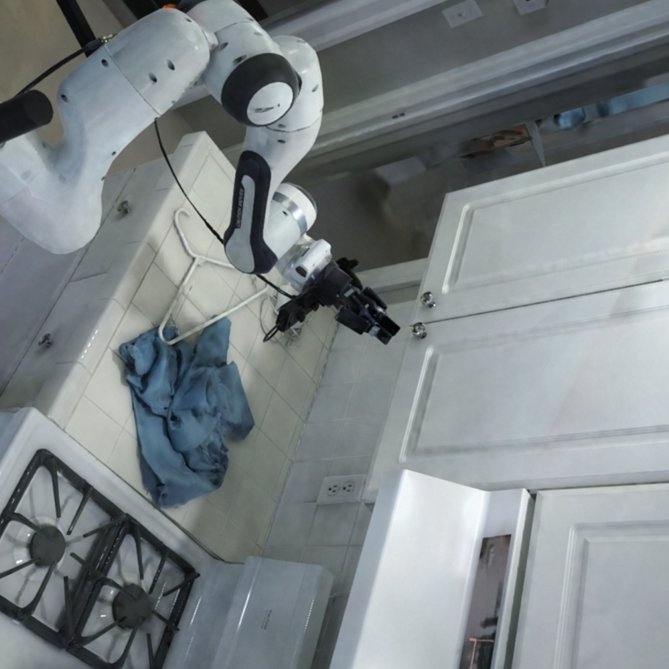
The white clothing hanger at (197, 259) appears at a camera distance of 1.93 meters.
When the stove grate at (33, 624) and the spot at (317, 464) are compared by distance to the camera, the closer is the stove grate at (33, 624).
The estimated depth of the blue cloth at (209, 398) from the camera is 1.81 meters.
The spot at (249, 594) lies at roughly 1.73 meters from the camera.
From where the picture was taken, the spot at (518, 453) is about 1.39 meters away.
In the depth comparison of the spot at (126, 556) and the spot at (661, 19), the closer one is the spot at (126, 556).
